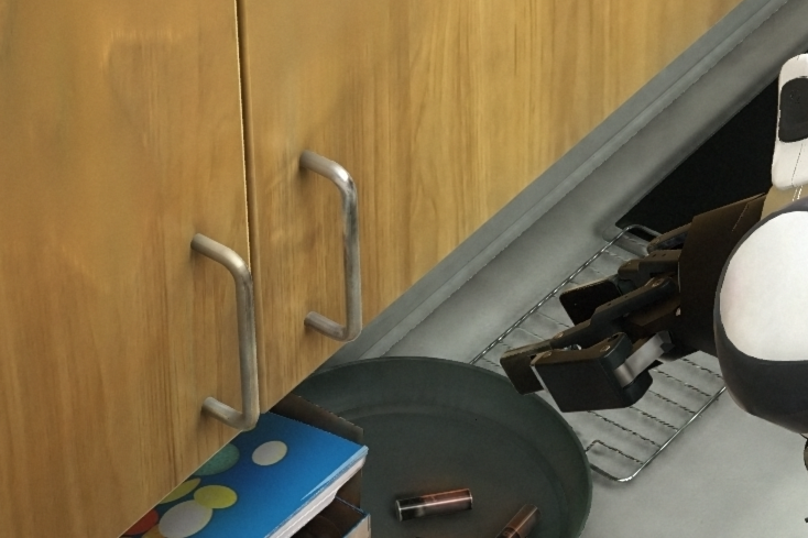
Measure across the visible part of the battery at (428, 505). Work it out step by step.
True size ≈ 5.1 cm
Edges: (396, 511), (472, 498)
Size in pixels = √((472 - 396)² + (511 - 498)²) = 77 px
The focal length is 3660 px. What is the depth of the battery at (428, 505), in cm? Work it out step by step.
Distance = focal length · true size / size in pixels = 3660 · 5.1 / 77 = 242.4 cm
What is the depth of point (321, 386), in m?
2.476
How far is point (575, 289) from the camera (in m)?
1.749
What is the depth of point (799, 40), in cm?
282.5
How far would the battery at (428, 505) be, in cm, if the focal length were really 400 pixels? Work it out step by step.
Distance = focal length · true size / size in pixels = 400 · 5.1 / 77 = 26.5 cm
